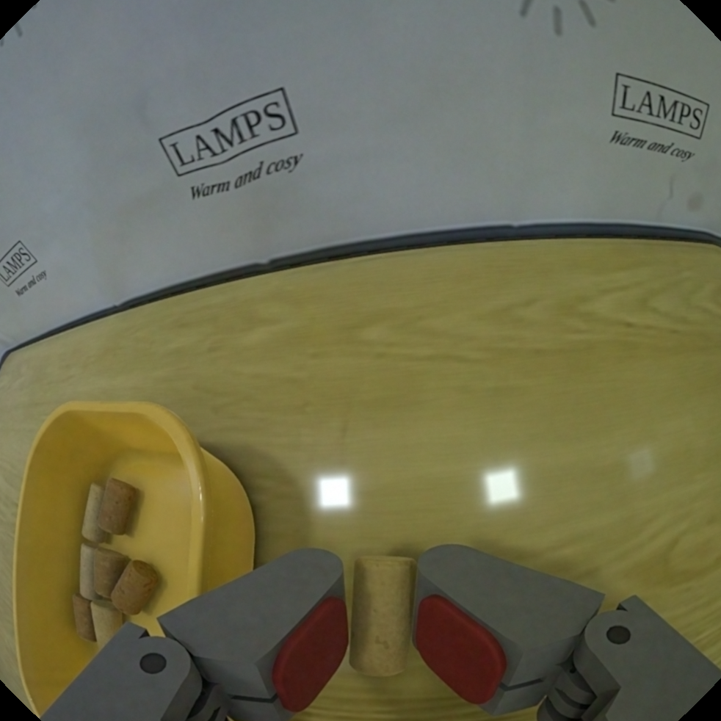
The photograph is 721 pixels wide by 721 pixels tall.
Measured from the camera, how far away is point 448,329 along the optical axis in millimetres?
192

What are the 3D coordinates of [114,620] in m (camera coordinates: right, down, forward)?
(-0.154, 0.163, 0.121)

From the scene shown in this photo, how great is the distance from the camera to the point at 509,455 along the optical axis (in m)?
0.150

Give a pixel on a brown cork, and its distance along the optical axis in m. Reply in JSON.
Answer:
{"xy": [131, 602], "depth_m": 0.123}

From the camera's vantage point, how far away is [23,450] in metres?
0.224

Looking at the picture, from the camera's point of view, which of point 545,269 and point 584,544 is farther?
point 545,269

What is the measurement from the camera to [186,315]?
24.8 cm

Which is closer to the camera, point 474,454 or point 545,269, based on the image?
point 474,454

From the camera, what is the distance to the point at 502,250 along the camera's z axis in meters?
0.214

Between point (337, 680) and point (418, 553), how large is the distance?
0.081 meters

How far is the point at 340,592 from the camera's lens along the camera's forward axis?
73 mm

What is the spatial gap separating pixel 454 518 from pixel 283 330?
0.508 feet

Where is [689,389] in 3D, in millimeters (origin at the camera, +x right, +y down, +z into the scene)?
(208, 18, 135)

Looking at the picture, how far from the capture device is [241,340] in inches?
8.68

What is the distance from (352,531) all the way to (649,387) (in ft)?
0.620

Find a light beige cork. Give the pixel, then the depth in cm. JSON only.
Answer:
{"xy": [384, 589], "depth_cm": 8.1}

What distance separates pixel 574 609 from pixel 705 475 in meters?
0.165

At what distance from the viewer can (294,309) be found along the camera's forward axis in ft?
0.734
